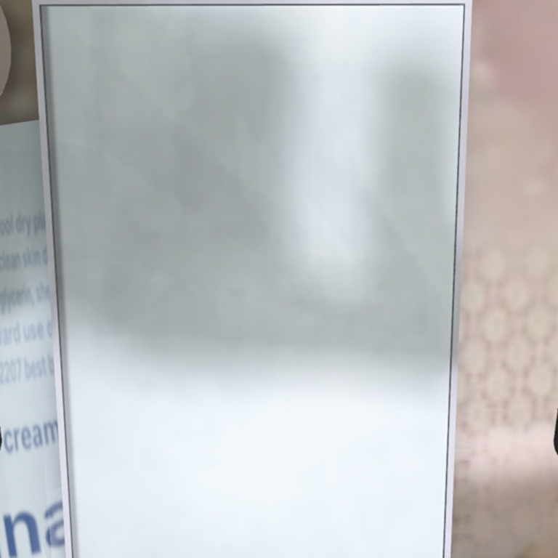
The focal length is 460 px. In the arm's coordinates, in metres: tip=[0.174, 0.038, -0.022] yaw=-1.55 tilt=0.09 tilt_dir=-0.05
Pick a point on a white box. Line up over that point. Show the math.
White box: pixel (328, 330)
Spot straight below the gripper: (277, 373)
Offset right in the picture ≈ 0.011 m
Offset up in the picture ≈ 0.010 m
Picture right, in the arm's axes = (cos(yaw), sin(yaw)) = (cos(-1.55), sin(-1.55)) = (0.021, -1.000)
Picture up, in the arm's axes = (-sin(yaw), cos(yaw)) = (1.000, 0.021)
Move = offset right × picture right + offset up × picture up = 0.011 × (0.021, -1.000) + 0.010 × (1.000, 0.021) = (0.010, -0.011) m
Target = tip + move = (0.174, 0.038) + (0.010, -0.011) = (0.184, 0.027) m
Length of the move = √(0.010² + (-0.011)²) = 0.015 m
Lined up before the move (within 0.02 m)? 0.015 < 0.02, so yes
